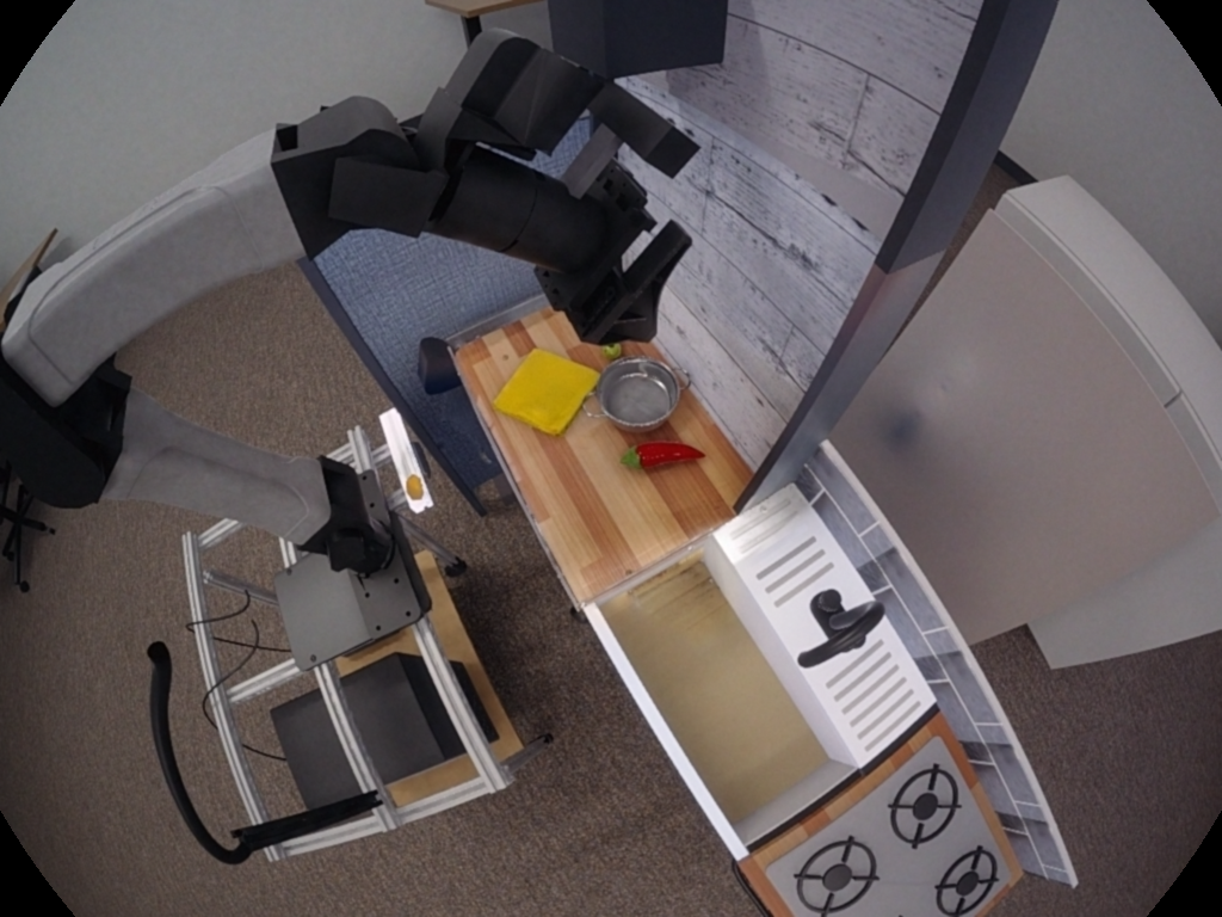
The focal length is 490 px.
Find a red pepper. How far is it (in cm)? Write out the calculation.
Pixel: (649, 456)
Endpoints: (620, 460), (693, 447)
Apparent size = sqrt((693 - 620)**2 + (460 - 447)**2) = 74 px
Actual size ~ 8.5 cm
Depth = focal length * actual size / apparent size = 490 * 8.5 / 74 = 56.3 cm
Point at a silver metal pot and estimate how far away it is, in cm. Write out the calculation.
Pixel: (624, 385)
Endpoints: (613, 425), (658, 360)
Apparent size = sqrt((658 - 613)**2 + (425 - 360)**2) = 79 px
Actual size ~ 9.8 cm
Depth = focal length * actual size / apparent size = 490 * 9.8 / 79 = 60.8 cm
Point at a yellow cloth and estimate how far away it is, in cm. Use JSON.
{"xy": [542, 383], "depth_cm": 61.1}
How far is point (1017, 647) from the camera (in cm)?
87.3
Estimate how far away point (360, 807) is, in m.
0.356
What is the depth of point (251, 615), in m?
0.998
